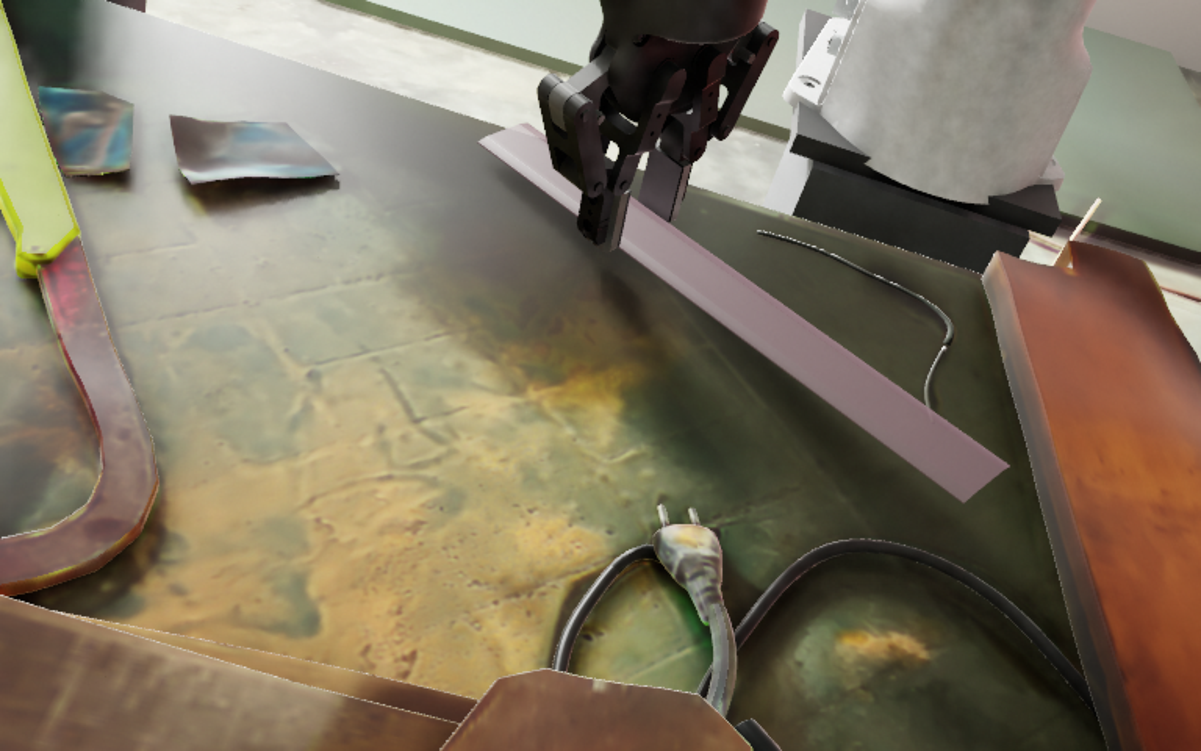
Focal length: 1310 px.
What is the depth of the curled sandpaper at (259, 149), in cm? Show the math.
Real span ≈ 6.9 cm
Opposite edges: (175, 149), (314, 149)
Span in the image = 314 − 175 = 139 px
Distance = focal length × real span ÷ span in the image = 1310 × 6.9 ÷ 139 = 65.0 cm
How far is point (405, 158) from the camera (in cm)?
67.2
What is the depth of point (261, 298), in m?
0.558
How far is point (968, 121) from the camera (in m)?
0.768
